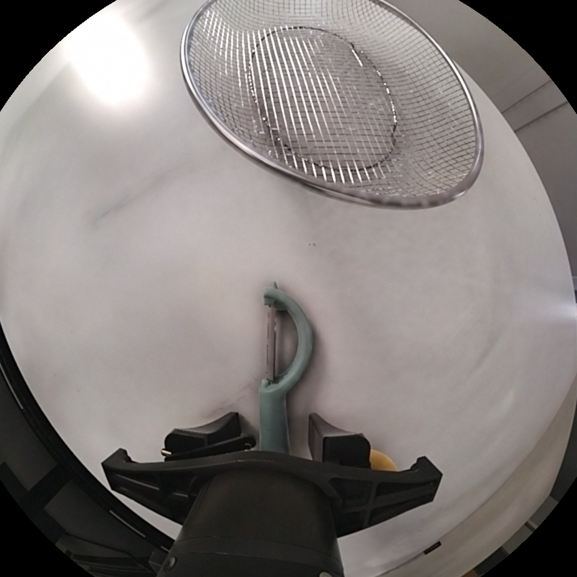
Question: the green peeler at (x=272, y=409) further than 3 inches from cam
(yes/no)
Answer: yes

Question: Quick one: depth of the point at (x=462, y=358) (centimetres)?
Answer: 17.1 centimetres

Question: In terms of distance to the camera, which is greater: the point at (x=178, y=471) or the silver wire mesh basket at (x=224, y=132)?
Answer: the silver wire mesh basket at (x=224, y=132)

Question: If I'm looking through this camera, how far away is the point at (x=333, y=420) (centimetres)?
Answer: 16.2 centimetres

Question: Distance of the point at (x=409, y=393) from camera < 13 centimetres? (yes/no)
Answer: no

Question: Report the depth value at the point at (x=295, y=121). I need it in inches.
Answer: 6.2 inches

